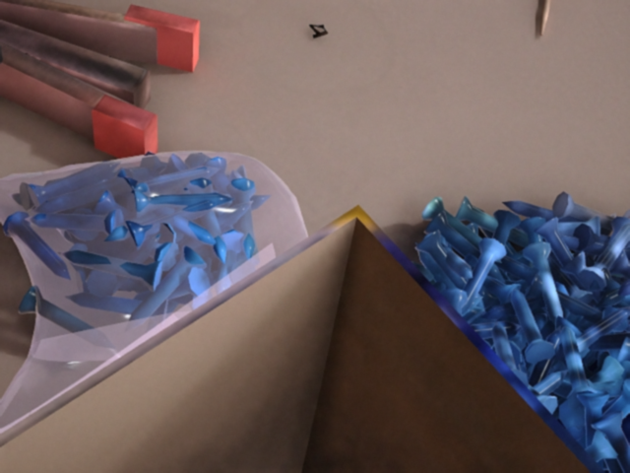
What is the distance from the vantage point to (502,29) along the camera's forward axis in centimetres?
35.0

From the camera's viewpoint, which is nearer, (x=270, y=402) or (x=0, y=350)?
(x=270, y=402)

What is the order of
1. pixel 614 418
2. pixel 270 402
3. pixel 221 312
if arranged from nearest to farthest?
1. pixel 221 312
2. pixel 270 402
3. pixel 614 418

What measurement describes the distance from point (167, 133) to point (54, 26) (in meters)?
0.046

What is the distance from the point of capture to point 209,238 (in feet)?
0.853

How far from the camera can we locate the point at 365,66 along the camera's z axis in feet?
1.097

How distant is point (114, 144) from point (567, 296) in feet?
0.405

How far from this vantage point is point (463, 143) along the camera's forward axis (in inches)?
12.59

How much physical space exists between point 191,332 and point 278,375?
0.122 ft

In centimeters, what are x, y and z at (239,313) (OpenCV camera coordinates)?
(-1.1, 1.1, 16.2)

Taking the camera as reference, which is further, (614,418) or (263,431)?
(614,418)

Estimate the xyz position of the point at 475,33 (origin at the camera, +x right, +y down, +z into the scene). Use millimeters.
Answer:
(49, -62, 348)

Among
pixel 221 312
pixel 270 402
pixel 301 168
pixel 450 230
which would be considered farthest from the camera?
pixel 301 168

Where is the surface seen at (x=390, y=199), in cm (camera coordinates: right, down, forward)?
(2.0, -1.0, 30.5)

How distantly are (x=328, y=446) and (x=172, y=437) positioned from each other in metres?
0.046

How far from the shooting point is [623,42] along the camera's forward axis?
35.2cm

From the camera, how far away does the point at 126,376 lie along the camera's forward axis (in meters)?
0.153

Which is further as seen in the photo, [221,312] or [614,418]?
[614,418]

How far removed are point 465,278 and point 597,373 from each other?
0.038 m

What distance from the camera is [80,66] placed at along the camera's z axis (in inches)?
12.04

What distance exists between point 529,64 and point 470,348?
0.205 meters

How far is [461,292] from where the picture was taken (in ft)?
0.882

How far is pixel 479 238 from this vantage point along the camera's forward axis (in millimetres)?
287
